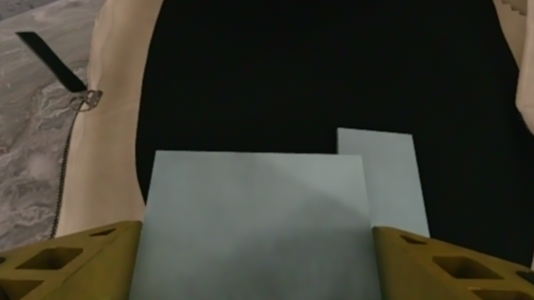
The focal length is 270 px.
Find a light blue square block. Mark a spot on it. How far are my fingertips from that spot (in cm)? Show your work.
Where the fingertips would meet: at (256, 235), depth ≈ 9.5 cm
Light blue square block: at (225, 230), depth ≈ 8.9 cm
Ahead = object depth - fingertip depth = 8.9 - 9.5 = -0.6 cm
Right of the fingertips ≈ -1.0 cm
Down from the fingertips ≈ -0.3 cm
Distance = √(ahead² + right² + down²) = √((-0.6)² + (-1.0)² + (-0.3)²) = 1.2 cm
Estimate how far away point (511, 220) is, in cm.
15.7
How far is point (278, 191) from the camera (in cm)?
9.4
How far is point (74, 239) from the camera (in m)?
0.074
